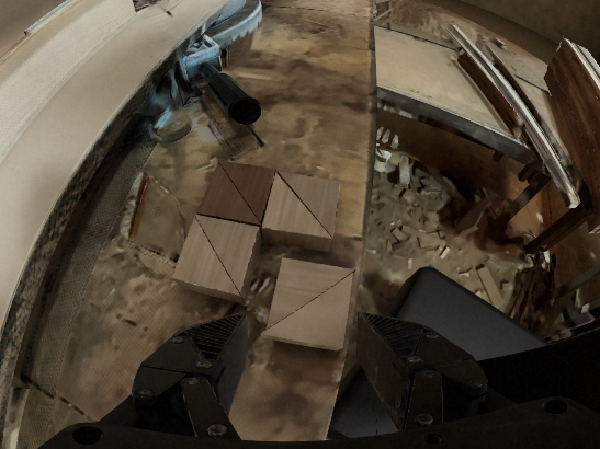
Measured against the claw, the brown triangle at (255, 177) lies left.
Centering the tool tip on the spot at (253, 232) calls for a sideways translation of three centimetres left.
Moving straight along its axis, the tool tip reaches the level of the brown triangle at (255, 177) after seven centimetres.
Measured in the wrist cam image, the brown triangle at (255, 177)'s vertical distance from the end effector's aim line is ten centimetres up.
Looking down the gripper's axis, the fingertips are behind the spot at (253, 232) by five centimetres.
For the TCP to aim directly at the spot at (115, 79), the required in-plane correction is sixteen centimetres left and nineteen centimetres up.
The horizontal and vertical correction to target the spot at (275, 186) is two centimetres left and nine centimetres up.
